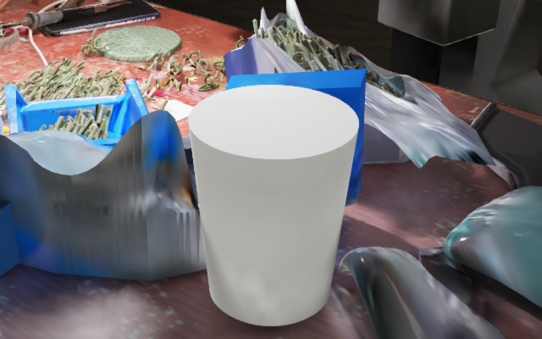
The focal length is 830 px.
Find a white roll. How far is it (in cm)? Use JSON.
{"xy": [295, 190], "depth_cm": 53.5}
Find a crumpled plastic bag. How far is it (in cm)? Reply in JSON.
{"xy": [92, 190], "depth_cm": 59.6}
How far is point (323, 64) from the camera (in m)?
0.794
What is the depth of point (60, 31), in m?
1.113
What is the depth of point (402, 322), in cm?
56.0
